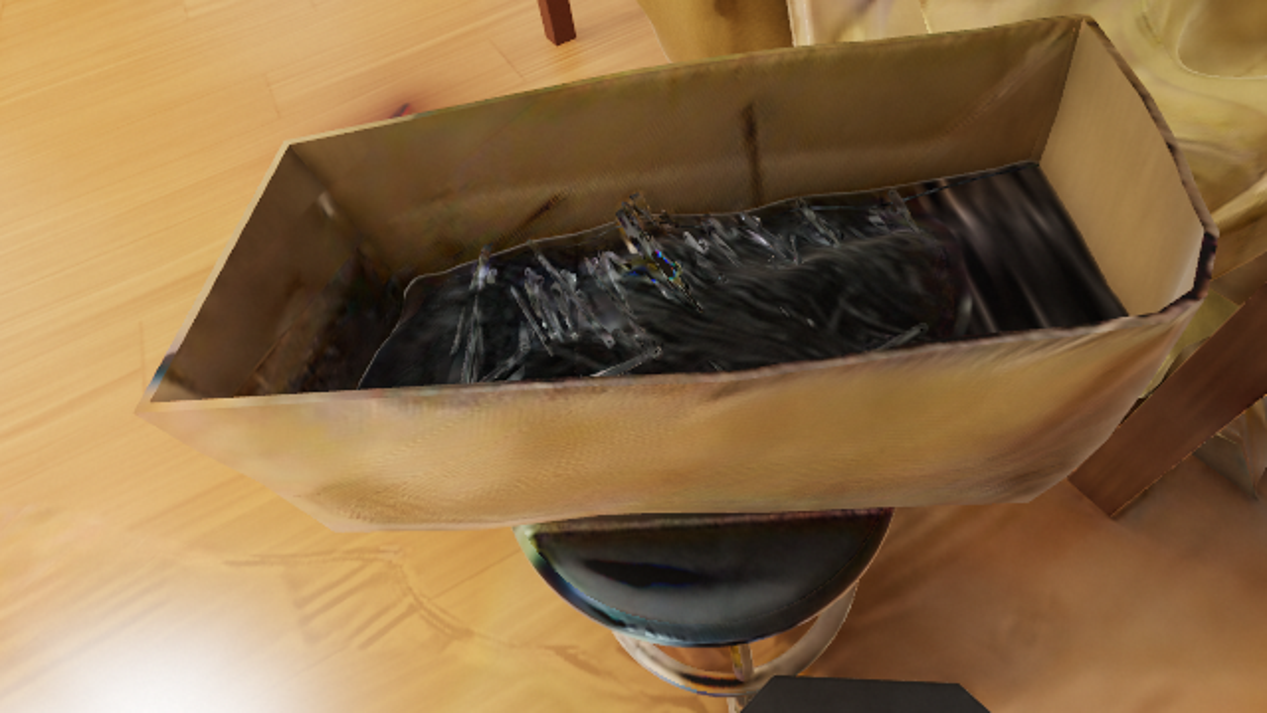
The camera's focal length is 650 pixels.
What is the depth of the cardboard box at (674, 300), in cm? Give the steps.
Physical size ≈ 43.5 cm
Opposite edges: (162, 359), (1217, 239)
Size in pixels = √((1217 - 162)² + (359 - 239)²) = 1062 px
Distance from the camera = focal length · physical size / size in pixels = 650 · 43.5 / 1062 = 26.6 cm
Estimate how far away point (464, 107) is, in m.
0.34
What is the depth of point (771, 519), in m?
0.42
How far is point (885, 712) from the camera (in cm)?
30.9
